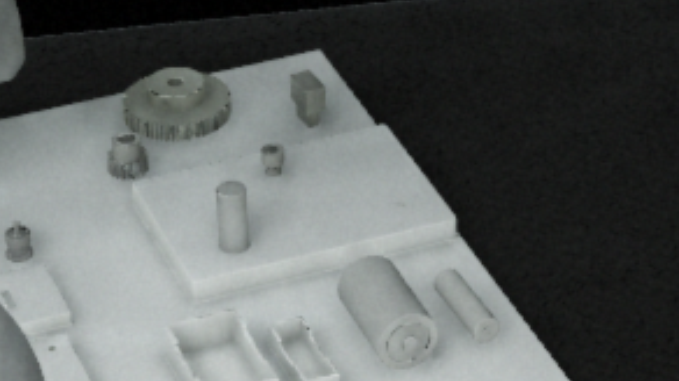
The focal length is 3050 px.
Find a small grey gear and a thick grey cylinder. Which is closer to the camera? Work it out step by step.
Small grey gear: at (133, 159), depth ≈ 169.9 cm
Thick grey cylinder: at (391, 324), depth ≈ 153.2 cm
Depths: 153.2 < 169.9
Closer: thick grey cylinder
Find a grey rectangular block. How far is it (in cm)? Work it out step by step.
Position in the image: (308, 94)
Edges: (308, 69), (308, 127)
Apparent size = 127 - 69 = 58 px
Actual size ≈ 3.3 cm
Depth = focal length × actual size / apparent size = 3050 × 3.3 / 58 = 173.5 cm
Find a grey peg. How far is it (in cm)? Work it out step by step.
Position in the image: (236, 240)
Edges: (232, 181), (232, 253)
Apparent size = 253 - 181 = 72 px
Actual size ≈ 3.9 cm
Depth = focal length × actual size / apparent size = 3050 × 3.9 / 72 = 165.2 cm
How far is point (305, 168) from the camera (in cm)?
168.5
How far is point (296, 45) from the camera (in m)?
1.831
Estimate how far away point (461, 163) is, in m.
1.725
